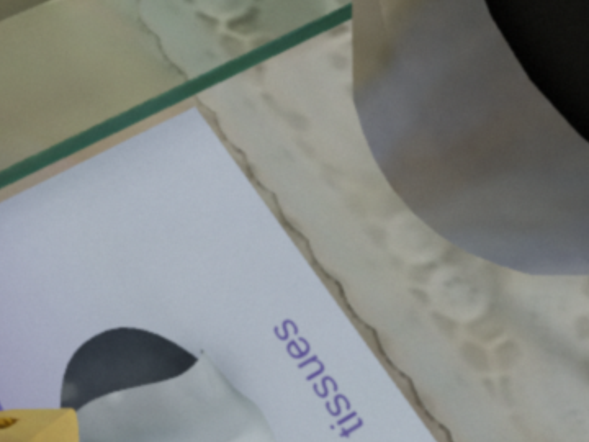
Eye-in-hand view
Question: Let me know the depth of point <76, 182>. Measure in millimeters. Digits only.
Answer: 313

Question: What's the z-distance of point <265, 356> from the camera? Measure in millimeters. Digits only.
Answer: 294

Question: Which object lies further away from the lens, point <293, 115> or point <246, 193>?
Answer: point <293, 115>

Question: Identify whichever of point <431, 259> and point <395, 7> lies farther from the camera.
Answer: point <431, 259>

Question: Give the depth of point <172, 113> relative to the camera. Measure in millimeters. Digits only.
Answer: 404

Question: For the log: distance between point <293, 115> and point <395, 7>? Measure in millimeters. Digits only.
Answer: 383

